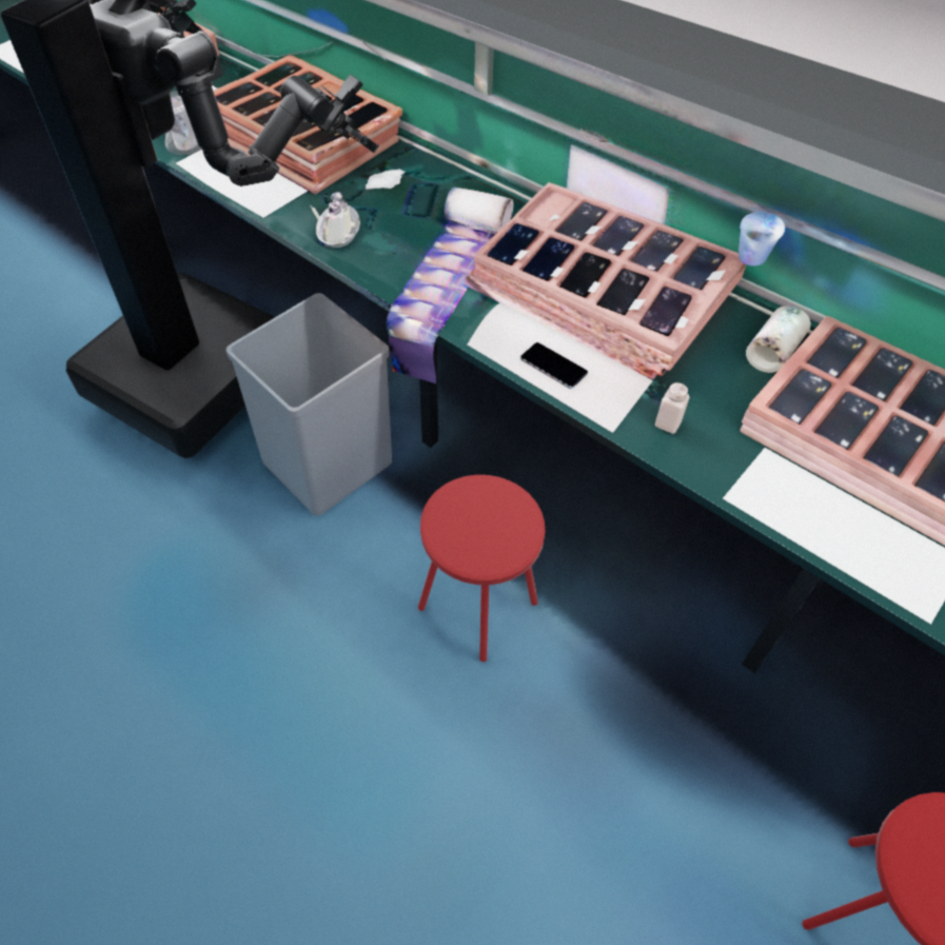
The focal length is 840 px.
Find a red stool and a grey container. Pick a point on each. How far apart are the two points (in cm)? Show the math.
Red stool: pixel (463, 519), depth ≈ 217.1 cm
Grey container: pixel (330, 379), depth ≈ 289.9 cm
Gap in the image plane ≈ 55.5 cm
Depth gap = 289.9 - 217.1 = 72.8 cm
Total distance = √(gap in the image plane² + depth gap²) = √(55.5² + 72.8²) = 91.5 cm
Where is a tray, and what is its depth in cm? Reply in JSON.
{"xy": [903, 483], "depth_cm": 172.3}
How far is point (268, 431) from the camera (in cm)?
262.6
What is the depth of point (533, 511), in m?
2.177
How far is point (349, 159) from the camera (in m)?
2.673
